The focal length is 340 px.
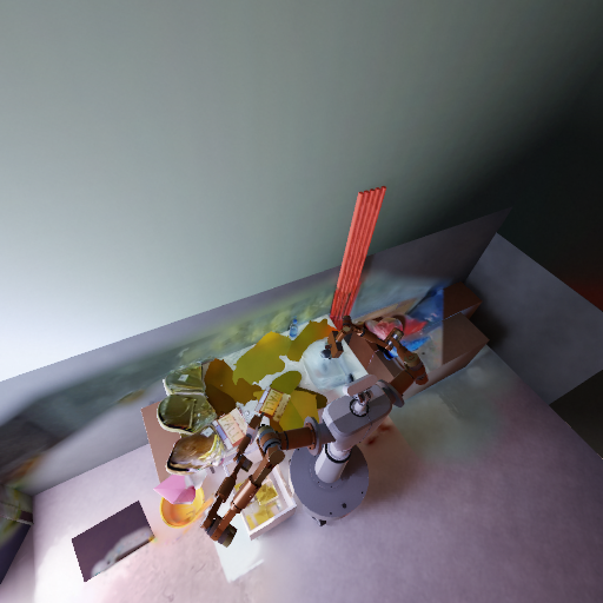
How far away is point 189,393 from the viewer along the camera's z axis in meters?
2.067

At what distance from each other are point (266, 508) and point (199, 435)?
3.106ft

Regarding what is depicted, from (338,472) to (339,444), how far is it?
0.702m

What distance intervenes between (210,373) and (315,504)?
1070 mm

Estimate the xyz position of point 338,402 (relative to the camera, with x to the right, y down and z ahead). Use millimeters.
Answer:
(169, 459, 1558)

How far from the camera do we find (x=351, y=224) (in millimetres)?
1941

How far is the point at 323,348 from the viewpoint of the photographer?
2365 millimetres

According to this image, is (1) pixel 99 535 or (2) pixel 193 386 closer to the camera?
(2) pixel 193 386

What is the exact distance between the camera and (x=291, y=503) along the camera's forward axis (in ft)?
7.335

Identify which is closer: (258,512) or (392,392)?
(392,392)

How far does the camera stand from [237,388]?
2.164 m

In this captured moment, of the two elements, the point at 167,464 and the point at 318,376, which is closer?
the point at 167,464

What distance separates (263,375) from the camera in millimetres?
2235

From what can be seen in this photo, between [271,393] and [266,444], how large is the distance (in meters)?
0.646

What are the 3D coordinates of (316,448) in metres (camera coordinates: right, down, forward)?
(0.065, 0.643, 1.500)

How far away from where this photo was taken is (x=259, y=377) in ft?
7.293

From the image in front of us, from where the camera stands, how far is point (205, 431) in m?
1.902
